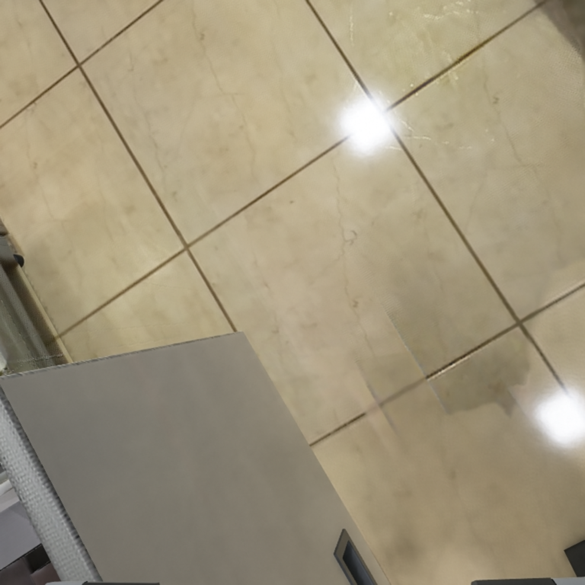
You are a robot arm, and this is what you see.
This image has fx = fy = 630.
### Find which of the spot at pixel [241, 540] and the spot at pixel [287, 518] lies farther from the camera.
spot at pixel [287, 518]

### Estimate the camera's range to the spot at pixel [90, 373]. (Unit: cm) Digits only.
27

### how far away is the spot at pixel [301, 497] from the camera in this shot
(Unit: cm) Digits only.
42

